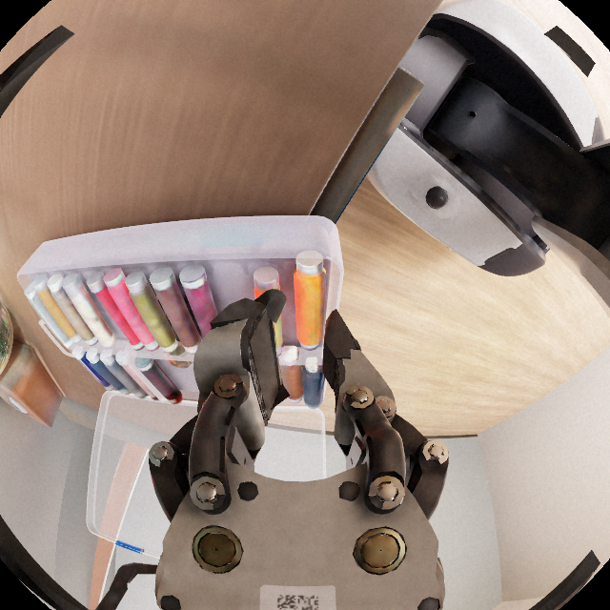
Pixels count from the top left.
Judging from the image, how far is the spot at (337, 56) from the orange-yellow spool at (310, 300) (cm)?
11.5
Judging from the image, how far is the spot at (468, 124) from the spot at (168, 340) (cm)?
67.5
Judging from the image, how far is the spot at (213, 76) from the spot at (383, 8) (cm)?
8.3
Judging from the image, how far is the spot at (208, 149) from the spot at (11, 312) (cm)?
33.7
Compute the depth of the spot at (213, 76) in camera coordinates. Give it in cm.
8.8
